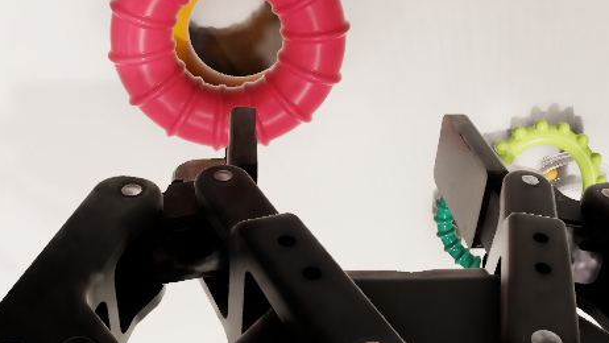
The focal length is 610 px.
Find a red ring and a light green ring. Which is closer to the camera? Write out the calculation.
Red ring: pixel (311, 31), depth ~ 22.5 cm
Light green ring: pixel (559, 136), depth ~ 27.8 cm
Comparison: 22.5 < 27.8
Answer: red ring
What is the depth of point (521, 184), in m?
0.122
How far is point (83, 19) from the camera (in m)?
0.276
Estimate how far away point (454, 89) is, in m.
0.286
